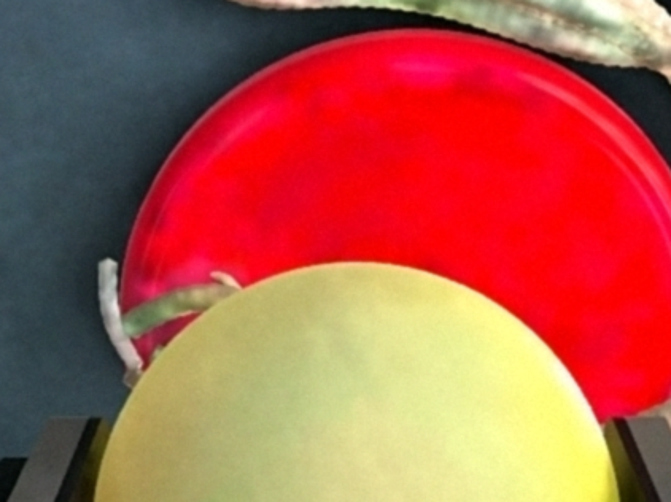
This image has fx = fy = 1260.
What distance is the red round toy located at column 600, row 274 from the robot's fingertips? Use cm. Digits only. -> 6
